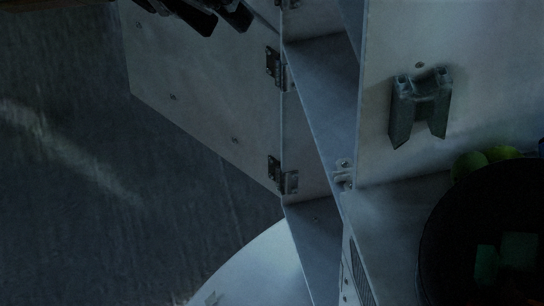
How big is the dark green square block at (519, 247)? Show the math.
Physical size ≈ 3.2 cm
Edges: (517, 270), (521, 232)
Apparent size = √((521 − 517)² + (270 − 232)²) = 38 px
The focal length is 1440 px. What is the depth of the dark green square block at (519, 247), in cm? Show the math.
Distance from the camera = focal length × physical size / apparent size = 1440 × 3.2 / 38 = 121.3 cm
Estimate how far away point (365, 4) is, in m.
1.054
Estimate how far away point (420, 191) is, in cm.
123.4
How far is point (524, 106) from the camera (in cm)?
120.2
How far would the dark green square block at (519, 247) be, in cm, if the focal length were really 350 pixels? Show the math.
Distance from the camera = focal length × physical size / apparent size = 350 × 3.2 / 38 = 29.5 cm
